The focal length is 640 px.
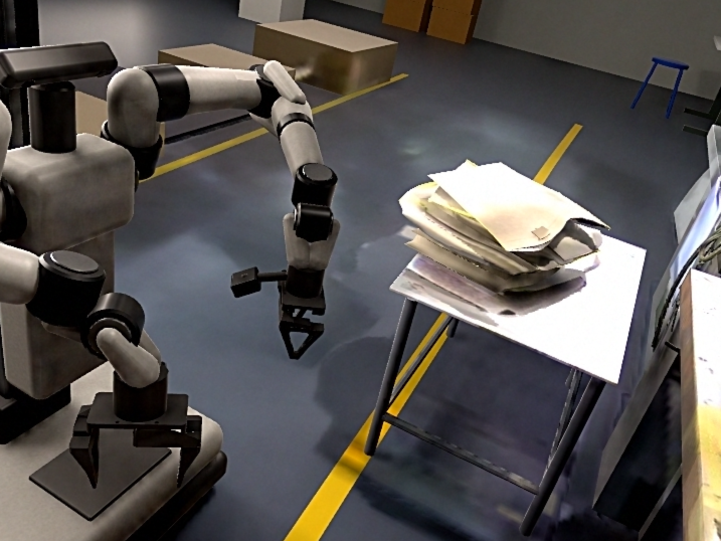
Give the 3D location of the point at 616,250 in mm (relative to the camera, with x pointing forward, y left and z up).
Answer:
(1800, -710, 54)

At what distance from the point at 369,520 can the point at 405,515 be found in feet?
0.289

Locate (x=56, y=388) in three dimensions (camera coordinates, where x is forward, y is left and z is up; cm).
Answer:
(103.3, 49.9, -19.4)

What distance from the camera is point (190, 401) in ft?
5.279

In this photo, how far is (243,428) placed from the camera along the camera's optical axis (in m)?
1.565

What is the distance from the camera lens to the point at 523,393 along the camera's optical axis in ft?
6.309

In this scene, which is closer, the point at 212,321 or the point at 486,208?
the point at 486,208

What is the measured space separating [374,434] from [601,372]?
55.7 centimetres

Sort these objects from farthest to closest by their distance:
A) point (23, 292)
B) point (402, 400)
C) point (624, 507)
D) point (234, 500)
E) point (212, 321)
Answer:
point (212, 321) → point (402, 400) → point (624, 507) → point (234, 500) → point (23, 292)

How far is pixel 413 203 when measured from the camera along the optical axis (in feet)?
5.162

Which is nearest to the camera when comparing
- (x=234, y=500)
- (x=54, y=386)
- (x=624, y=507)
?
(x=54, y=386)

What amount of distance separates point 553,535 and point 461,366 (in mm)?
607

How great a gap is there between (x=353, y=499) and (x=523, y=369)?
2.681ft

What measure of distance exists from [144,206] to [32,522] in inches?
64.65

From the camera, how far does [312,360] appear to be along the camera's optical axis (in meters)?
1.857

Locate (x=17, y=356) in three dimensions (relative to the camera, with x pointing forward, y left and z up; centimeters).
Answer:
(99.0, 54.1, -13.6)

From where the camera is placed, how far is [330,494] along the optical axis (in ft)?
4.737

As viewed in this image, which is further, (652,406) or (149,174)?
(652,406)

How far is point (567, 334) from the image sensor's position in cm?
134.8

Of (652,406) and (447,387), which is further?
(447,387)

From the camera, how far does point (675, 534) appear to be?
145.3cm

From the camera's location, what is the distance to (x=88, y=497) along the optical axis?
42.35 inches

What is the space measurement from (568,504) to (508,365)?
21.26 inches
